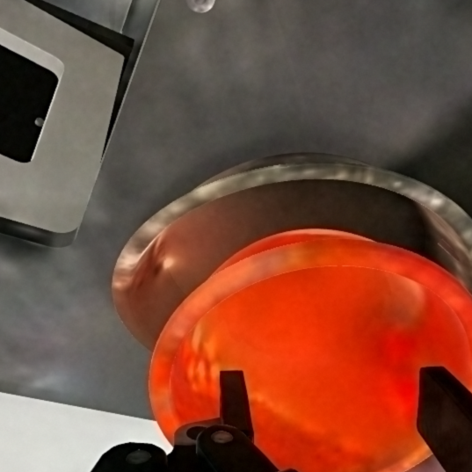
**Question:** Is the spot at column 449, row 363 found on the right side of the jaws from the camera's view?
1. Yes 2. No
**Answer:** 1

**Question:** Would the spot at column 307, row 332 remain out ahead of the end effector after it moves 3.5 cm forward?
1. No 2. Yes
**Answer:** 2

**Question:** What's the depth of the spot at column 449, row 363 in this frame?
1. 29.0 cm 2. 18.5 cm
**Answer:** 2

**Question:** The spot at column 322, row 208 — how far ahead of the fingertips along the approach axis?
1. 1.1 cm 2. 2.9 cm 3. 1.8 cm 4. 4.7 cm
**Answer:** 2

